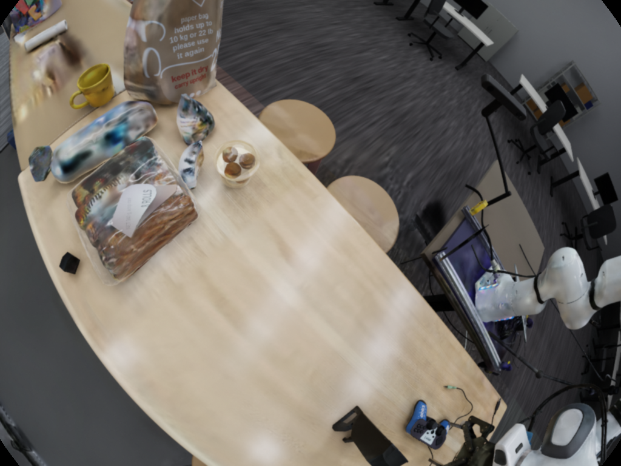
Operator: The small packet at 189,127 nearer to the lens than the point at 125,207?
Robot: no
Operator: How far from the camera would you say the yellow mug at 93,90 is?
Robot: About 38.4 cm from the camera.
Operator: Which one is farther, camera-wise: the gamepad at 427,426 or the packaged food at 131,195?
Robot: The gamepad, it's more distant.
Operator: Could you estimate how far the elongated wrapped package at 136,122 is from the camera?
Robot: That's 40.9 cm.
